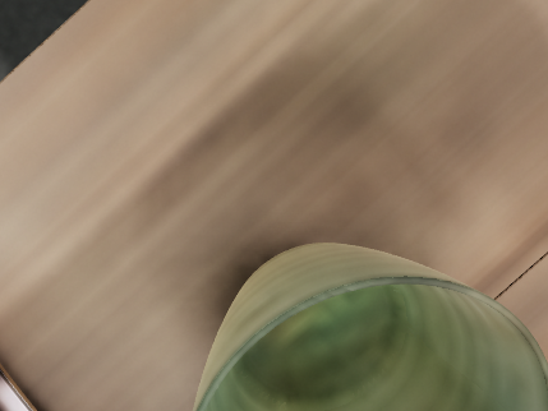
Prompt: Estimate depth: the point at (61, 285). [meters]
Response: 0.207

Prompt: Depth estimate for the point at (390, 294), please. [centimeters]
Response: 22.0

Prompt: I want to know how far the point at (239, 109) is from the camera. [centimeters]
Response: 19.9

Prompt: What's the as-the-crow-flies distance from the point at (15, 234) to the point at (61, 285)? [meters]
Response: 0.019

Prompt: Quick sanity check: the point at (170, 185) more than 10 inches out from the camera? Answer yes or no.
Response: no

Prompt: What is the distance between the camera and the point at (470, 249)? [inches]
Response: 8.9

